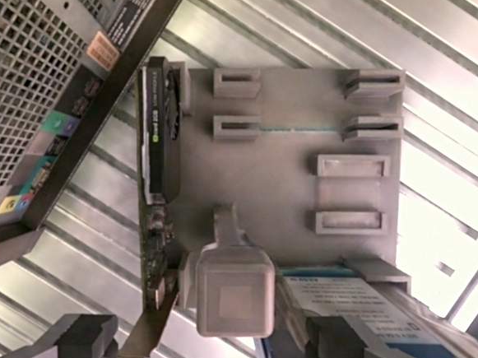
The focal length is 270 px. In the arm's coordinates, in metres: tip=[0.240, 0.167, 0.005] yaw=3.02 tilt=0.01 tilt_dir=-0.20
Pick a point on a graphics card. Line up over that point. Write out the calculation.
Graphics card: pixel (161, 121)
Spot straight below the gripper: (212, 310)
Error right in the image: about -0.033 m
Error up in the image: about 0.079 m
Image right, in the arm's axes = (cos(yaw), sin(yaw)) = (cos(3.02), sin(3.02)) = (-0.993, 0.121)
Image up, in the arm's axes = (-sin(yaw), cos(yaw)) = (-0.121, -0.993)
Move = error right * image right + error up * image up = -0.033 * (-0.993, 0.121) + 0.079 * (-0.121, -0.993) = (0.023, -0.082) m
New position = tip + move = (0.240, 0.167) + (0.023, -0.082) = (0.263, 0.085) m
Distance to move = sqrt(0.023^2 + (-0.082)^2) = 0.085 m
Lined up before moving (within 0.02 m)? 0.085 >= 0.02, so no
